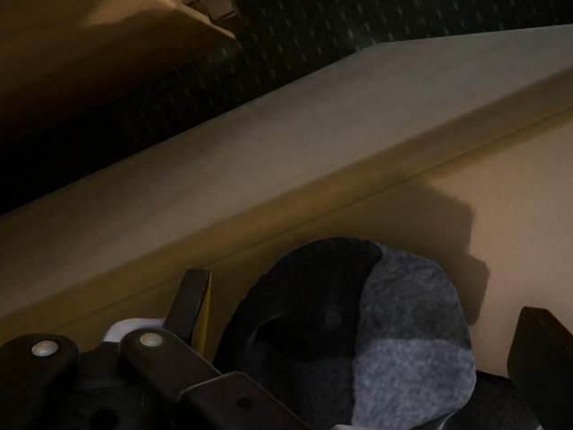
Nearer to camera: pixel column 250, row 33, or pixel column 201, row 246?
Pixel column 201, row 246.
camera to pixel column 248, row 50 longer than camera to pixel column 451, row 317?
Yes.
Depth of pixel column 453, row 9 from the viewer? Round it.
Approximately 0.80 m.
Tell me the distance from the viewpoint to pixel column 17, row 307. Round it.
Approximately 0.19 m.
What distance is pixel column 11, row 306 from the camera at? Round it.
Approximately 0.20 m.
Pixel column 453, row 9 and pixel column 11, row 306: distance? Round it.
Approximately 0.76 m.
